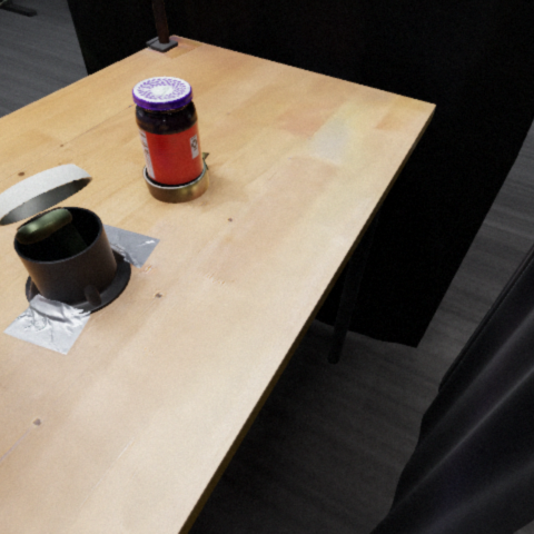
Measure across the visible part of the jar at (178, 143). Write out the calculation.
True size ≈ 6.8 cm
Endpoints: (142, 148), (200, 141)
Size in pixels = sqrt((200 - 142)^2 + (148 - 141)^2) = 58 px
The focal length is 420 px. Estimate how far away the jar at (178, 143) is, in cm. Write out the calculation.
Depth = focal length * true size / size in pixels = 420 * 6.8 / 58 = 49.2 cm
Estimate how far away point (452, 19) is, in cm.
71.5
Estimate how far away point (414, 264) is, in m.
1.13
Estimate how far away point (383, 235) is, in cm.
109.1
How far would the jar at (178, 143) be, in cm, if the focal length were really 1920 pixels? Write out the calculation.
Depth = focal length * true size / size in pixels = 1920 * 6.8 / 58 = 225.1 cm
